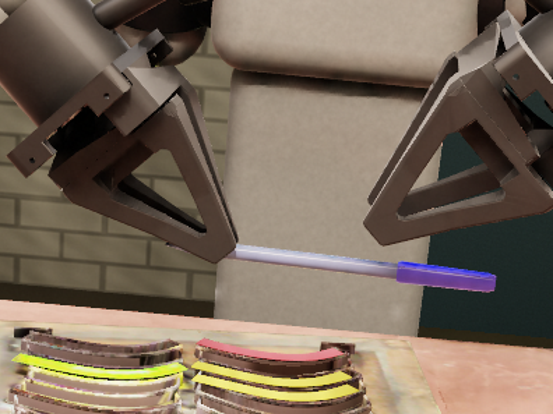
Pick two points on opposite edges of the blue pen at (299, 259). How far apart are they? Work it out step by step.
True span ~ 7.7 cm
Edge pixels: (232, 251), (396, 271)
Span in the image = sqrt((396 - 232)**2 + (271 - 251)**2) = 165 px
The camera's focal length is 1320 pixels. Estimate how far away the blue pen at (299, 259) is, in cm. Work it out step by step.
Distance from the camera = focal length * true span / span in the image = 1320 * 7.7 / 165 = 61.6 cm
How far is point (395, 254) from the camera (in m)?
1.042
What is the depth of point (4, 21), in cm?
57.7
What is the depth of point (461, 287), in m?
0.604
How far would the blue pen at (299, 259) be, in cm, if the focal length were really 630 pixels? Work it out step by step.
Distance from the camera = focal length * true span / span in the image = 630 * 7.7 / 165 = 29.4 cm
